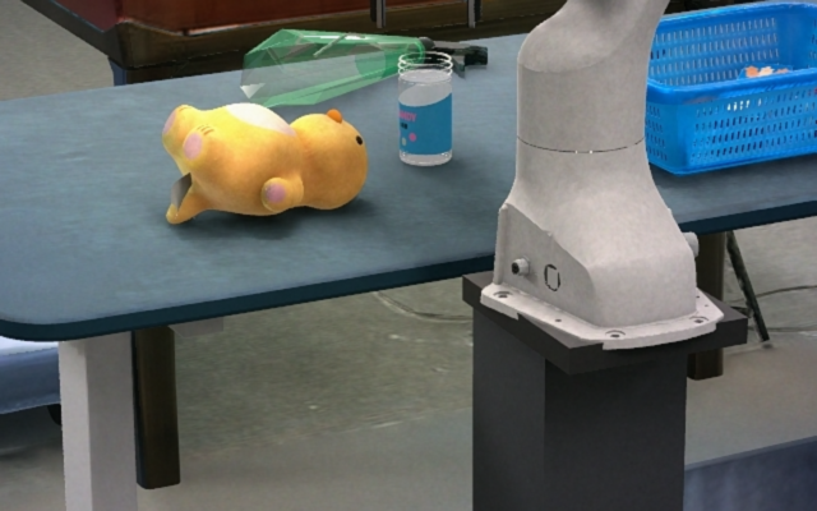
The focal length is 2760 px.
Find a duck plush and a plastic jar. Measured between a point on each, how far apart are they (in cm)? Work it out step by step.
Duck plush: at (329, 165), depth ≈ 265.4 cm
Plastic jar: at (420, 86), depth ≈ 279.7 cm
Offset across the image ≈ 12.2 cm
Depth offset = 279.7 − 265.4 = 14.3 cm
Total distance = √(offset across the image² + depth offset²) = √(12.2² + 14.3²) = 18.8 cm
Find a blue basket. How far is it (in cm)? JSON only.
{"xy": [678, 136], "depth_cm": 275.6}
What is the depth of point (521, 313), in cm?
234.3
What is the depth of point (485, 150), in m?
2.881
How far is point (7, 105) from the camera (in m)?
3.056
